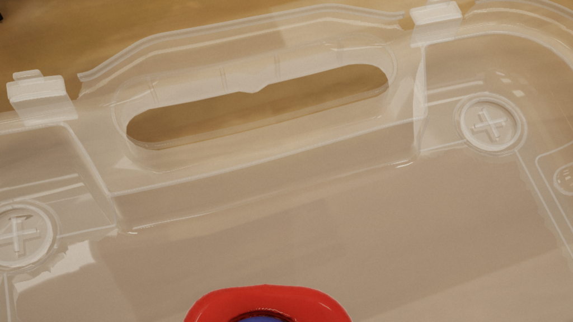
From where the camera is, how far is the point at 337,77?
0.273 meters

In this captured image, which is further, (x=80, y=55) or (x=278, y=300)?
(x=80, y=55)

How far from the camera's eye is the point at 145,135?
25.3 cm

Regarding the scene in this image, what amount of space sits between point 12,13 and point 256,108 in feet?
0.436

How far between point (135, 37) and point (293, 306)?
17.8 cm

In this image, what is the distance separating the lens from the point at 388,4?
11.69 inches

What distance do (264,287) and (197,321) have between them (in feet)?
0.066

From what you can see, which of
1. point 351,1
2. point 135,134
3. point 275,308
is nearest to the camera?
point 275,308

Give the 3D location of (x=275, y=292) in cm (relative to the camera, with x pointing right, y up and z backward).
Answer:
(-0.3, -3.6, -15.3)

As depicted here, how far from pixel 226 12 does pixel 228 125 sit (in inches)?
2.65

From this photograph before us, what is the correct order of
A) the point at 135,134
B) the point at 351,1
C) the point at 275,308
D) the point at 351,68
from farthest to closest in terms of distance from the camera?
the point at 351,1 → the point at 351,68 → the point at 135,134 → the point at 275,308

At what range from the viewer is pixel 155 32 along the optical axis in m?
0.280

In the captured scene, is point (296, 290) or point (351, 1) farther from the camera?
point (351, 1)

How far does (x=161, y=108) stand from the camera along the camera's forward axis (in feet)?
0.851

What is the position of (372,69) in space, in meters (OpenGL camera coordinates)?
(0.042, 0.045, -0.276)

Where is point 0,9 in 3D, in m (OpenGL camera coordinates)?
(-0.142, 0.075, -0.281)

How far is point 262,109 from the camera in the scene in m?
0.262

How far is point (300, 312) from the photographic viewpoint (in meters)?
0.150

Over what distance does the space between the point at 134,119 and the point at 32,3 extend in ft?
0.293

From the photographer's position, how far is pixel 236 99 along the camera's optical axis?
26.4 centimetres

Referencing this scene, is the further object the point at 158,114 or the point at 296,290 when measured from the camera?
the point at 158,114

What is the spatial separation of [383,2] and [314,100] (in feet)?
0.241

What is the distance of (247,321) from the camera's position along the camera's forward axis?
14.8cm
